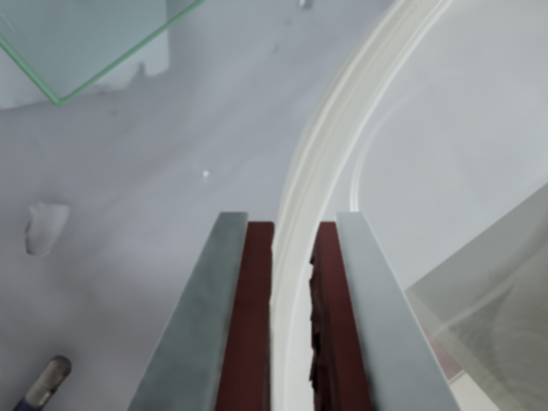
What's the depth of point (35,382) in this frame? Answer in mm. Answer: 176 mm, roughly.
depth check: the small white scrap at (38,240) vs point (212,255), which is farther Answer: The small white scrap at (38,240) is further.
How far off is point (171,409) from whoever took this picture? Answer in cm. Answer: About 3.8 cm.
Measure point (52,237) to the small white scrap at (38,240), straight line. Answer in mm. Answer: Best guess: 4 mm.
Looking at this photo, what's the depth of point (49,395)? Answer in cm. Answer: It's roughly 17.6 cm from the lens.
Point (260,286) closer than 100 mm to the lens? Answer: yes
